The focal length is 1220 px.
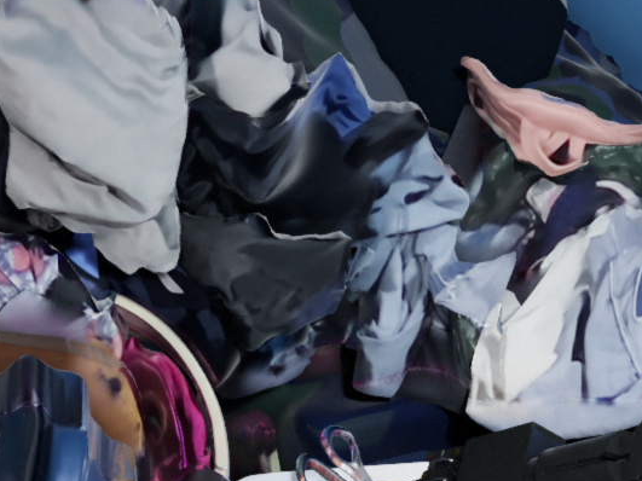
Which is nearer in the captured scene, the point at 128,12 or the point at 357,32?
the point at 128,12

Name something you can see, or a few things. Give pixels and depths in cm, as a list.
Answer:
- light grey cloth (53, 51): 120.9 cm
- dark grey clothing (313, 277): 145.2 cm

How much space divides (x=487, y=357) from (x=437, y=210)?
0.204m

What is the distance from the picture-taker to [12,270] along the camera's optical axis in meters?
1.351

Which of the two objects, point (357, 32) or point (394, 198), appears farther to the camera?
point (357, 32)

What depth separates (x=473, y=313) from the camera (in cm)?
156.6

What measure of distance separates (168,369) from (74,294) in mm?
135

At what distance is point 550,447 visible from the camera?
103.0cm

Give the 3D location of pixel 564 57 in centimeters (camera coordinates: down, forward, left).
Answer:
(-28.0, 187.4, -37.3)

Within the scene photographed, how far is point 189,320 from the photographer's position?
138.5 cm

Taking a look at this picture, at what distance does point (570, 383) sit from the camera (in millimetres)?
1526

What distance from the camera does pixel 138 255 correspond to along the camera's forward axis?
131.7cm

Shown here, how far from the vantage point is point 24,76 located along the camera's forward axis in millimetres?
1200

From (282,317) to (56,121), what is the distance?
36.9 centimetres

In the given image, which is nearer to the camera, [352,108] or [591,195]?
[352,108]

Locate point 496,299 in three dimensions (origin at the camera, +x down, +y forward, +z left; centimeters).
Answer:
(7.7, 159.4, -23.1)

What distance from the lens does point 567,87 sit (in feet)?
5.767

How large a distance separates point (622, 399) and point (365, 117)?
47.2 centimetres
